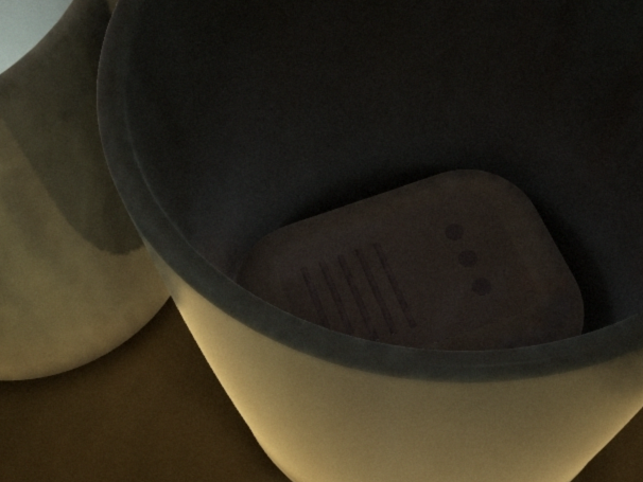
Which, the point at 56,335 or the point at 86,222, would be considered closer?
the point at 86,222

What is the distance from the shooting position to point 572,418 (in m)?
0.120

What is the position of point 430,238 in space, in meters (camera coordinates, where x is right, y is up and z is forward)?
(0.020, 0.000, 0.181)

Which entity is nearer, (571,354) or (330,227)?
(571,354)

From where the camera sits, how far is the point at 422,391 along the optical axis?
106 millimetres

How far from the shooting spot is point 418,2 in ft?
0.563

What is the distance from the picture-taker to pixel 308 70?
17.8 cm

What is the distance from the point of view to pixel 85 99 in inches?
5.75

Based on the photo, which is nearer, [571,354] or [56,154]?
[571,354]

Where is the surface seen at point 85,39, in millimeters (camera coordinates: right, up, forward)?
(-33, 28, 140)

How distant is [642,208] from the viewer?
0.171 m

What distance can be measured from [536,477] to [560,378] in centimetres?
4.8

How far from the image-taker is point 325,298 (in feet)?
0.579

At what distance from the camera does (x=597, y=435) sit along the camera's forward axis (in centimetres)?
13.7

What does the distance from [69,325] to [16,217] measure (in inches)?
1.52

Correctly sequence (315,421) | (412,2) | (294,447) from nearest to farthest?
(315,421) < (294,447) < (412,2)

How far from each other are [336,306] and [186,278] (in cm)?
6.8

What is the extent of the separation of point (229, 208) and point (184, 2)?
4.6 centimetres

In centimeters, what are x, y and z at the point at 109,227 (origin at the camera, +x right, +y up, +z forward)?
(-3.6, 0.2, 17.0)

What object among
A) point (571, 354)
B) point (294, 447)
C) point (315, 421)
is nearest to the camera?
point (571, 354)

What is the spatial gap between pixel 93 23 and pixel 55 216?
0.033m

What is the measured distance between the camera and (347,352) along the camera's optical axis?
104mm
